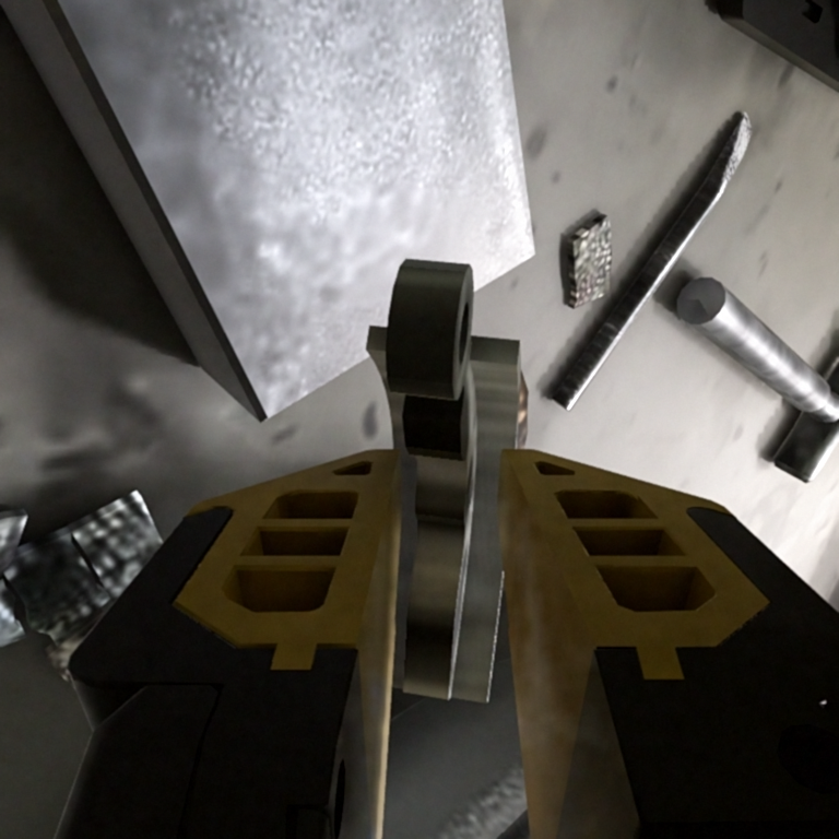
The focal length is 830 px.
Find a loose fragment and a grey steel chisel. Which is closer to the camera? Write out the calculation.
Loose fragment: pixel (51, 592), depth ≈ 21.8 cm
Grey steel chisel: pixel (657, 260), depth ≈ 32.2 cm
Comparison: 21.8 < 32.2
Answer: loose fragment
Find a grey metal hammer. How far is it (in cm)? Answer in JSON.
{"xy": [777, 367], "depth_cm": 39.8}
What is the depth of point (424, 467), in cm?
13.1
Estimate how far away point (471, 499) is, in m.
0.14
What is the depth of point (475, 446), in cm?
13.9
